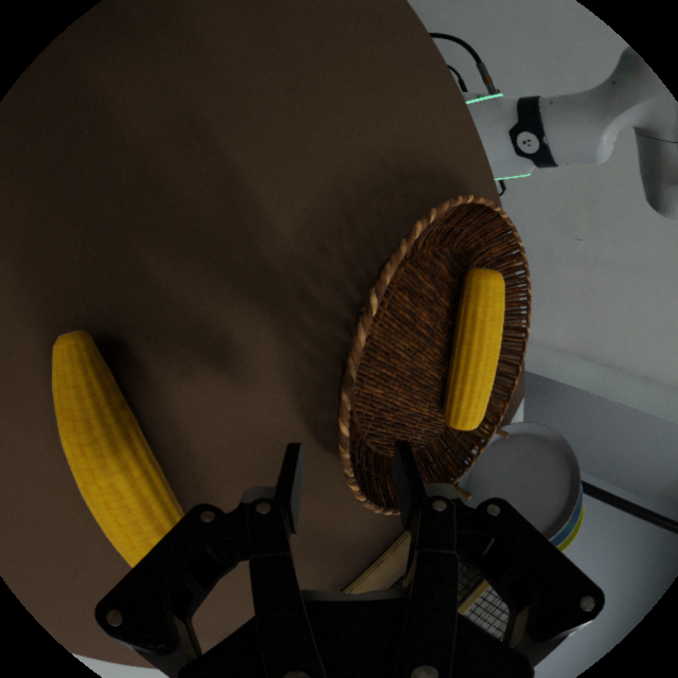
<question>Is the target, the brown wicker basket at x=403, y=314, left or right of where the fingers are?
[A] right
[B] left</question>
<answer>[A] right</answer>
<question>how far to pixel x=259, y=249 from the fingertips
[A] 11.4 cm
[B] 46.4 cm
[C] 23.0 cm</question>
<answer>[A] 11.4 cm</answer>
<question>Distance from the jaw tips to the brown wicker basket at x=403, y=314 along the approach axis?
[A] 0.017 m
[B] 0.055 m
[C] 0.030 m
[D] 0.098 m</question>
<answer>[D] 0.098 m</answer>
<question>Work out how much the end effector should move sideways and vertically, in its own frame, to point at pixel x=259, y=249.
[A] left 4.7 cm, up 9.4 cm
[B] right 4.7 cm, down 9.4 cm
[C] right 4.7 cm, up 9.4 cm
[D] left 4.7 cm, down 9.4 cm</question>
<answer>[A] left 4.7 cm, up 9.4 cm</answer>
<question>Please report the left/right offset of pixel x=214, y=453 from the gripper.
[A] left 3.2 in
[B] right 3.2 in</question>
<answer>[A] left 3.2 in</answer>
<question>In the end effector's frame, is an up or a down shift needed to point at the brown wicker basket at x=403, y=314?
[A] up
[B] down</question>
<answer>[A] up</answer>
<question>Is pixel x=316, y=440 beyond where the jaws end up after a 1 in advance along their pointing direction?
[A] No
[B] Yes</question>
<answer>[B] Yes</answer>
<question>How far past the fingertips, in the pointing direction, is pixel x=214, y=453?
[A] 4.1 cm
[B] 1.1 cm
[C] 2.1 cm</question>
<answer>[C] 2.1 cm</answer>
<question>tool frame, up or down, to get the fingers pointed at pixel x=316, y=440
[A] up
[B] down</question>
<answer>[B] down</answer>
